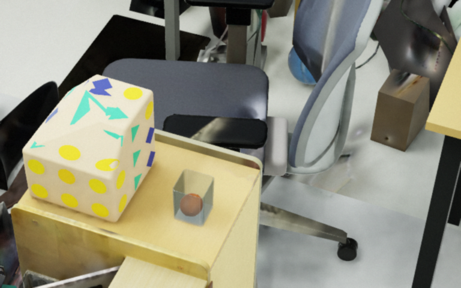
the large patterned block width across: 0.23m
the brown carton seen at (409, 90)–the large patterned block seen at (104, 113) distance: 1.73m
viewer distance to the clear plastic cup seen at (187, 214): 1.90m
